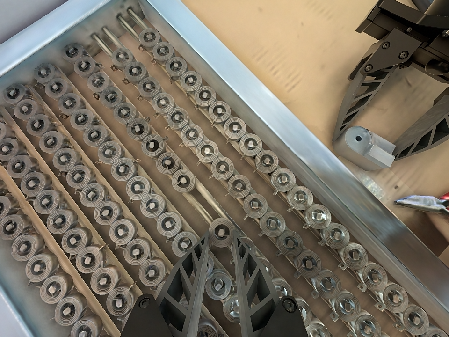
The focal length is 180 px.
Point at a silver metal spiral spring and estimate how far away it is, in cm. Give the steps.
Position in the image: (224, 285)
Edges: (208, 275), (229, 293)
Apparent span = sqrt((229 - 208)^2 + (293 - 275)^2) = 28 px
True span ≈ 2.2 cm
Depth = focal length * true span / apparent span = 180 * 2.2 / 28 = 14.1 cm
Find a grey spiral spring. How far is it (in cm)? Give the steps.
Position in the image: (216, 228)
Edges: (221, 217), (222, 247)
Apparent span = sqrt((222 - 221)^2 + (247 - 217)^2) = 30 px
True span ≈ 2.2 cm
Depth = focal length * true span / apparent span = 180 * 2.2 / 30 = 13.2 cm
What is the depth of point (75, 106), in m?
0.169
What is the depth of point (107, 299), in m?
0.143
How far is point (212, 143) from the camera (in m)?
0.164
